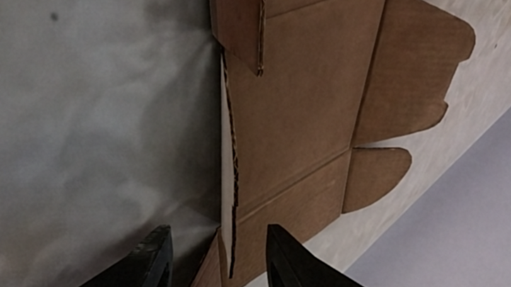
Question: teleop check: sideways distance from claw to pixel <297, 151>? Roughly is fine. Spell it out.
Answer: four centimetres right

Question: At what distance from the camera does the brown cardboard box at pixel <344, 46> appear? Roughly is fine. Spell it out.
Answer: nineteen centimetres

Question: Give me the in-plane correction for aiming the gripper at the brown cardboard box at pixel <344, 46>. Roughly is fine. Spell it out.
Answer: six centimetres right / six centimetres up

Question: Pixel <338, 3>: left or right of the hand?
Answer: right

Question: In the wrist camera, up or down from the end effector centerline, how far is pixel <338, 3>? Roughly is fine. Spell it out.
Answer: eight centimetres up

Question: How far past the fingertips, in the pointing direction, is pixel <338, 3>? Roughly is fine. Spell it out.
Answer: six centimetres

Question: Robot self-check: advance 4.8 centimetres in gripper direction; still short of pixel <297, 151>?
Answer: yes

